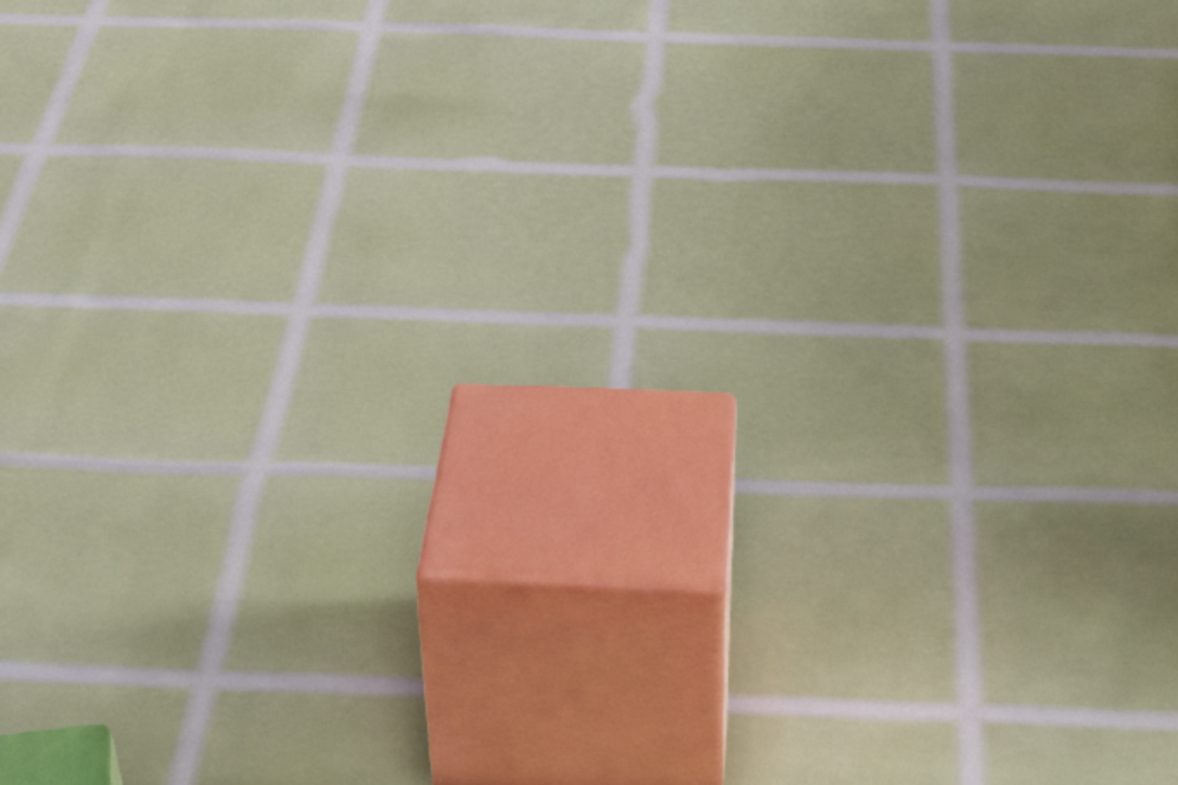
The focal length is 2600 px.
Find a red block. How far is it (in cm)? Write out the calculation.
Position in the image: (535, 656)
Edges: (417, 590), (729, 600)
Apparent span = √((729 − 417)² + (600 − 590)²) = 312 px
True span ≈ 3.4 cm
Depth = focal length × true span / apparent span = 2600 × 3.4 / 312 = 28.3 cm
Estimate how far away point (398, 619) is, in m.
0.330
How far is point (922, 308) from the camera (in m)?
0.379
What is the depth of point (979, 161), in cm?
40.6
